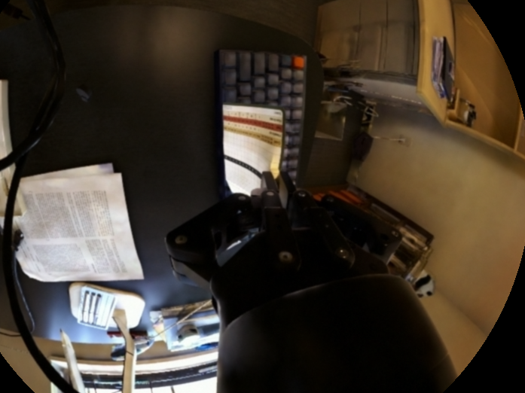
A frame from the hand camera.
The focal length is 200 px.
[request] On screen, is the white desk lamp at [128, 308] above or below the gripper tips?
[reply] below
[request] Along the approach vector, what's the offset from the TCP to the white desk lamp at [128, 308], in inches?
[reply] 1.3 inches
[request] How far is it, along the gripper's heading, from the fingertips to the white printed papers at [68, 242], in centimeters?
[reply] 2.3 centimeters
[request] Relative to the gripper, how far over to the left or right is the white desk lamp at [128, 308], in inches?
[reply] 11.0 inches to the left
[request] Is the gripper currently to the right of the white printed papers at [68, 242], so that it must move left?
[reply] yes
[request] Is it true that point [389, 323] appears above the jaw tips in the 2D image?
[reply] no
